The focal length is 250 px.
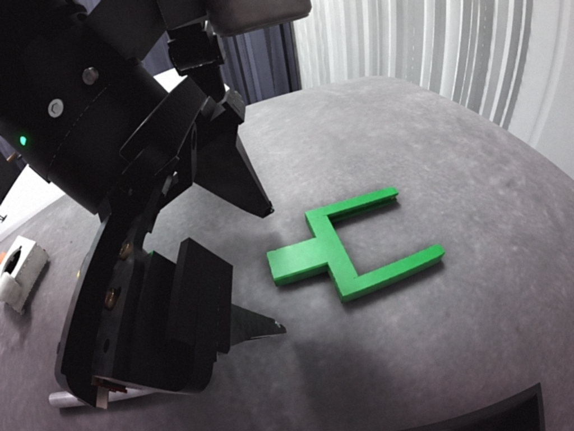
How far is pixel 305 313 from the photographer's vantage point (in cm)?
13.9

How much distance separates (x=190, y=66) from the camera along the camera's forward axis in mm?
324

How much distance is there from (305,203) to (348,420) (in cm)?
15.6

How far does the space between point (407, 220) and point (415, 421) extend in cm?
13.7

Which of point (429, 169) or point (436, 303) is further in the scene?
point (429, 169)

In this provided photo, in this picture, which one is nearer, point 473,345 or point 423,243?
point 473,345

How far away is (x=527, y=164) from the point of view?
0.651ft

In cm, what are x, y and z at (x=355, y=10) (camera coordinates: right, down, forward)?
(42.7, -128.1, 115.9)

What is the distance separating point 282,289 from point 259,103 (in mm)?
317

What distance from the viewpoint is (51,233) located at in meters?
0.231

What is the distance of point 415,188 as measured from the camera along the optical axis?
19.5 cm

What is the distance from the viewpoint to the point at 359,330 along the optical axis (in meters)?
0.126

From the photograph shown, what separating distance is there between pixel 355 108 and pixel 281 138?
12.4 centimetres

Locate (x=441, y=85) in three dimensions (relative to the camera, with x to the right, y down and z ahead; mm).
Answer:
(760, -636, 946)

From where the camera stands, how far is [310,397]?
0.104 meters

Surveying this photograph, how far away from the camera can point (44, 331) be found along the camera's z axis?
0.135 meters

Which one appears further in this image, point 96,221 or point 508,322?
point 96,221

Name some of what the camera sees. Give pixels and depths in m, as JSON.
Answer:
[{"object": "holder", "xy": [331, 259], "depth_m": 0.149}, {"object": "housing", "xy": [23, 265], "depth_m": 0.156}]
